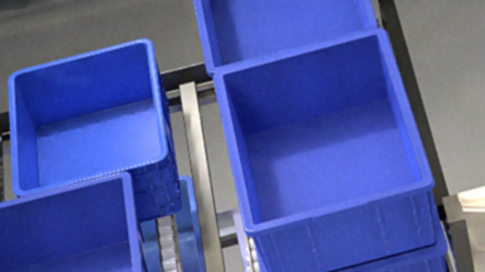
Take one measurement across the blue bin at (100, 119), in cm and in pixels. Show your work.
Actual span: about 36.0 cm
Opposite edges: (11, 149), (171, 126)
Span in the image = sqrt((171 - 11)^2 + (149 - 126)^2) = 162 px
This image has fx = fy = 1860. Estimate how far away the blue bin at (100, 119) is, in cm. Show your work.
Depth = focal length * actual span / span in the image = 1860 * 36.0 / 162 = 413.3 cm
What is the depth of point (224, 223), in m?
4.789
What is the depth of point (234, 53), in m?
4.041
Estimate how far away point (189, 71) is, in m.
4.320
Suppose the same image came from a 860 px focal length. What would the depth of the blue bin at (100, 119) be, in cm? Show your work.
Depth = focal length * actual span / span in the image = 860 * 36.0 / 162 = 191.1 cm
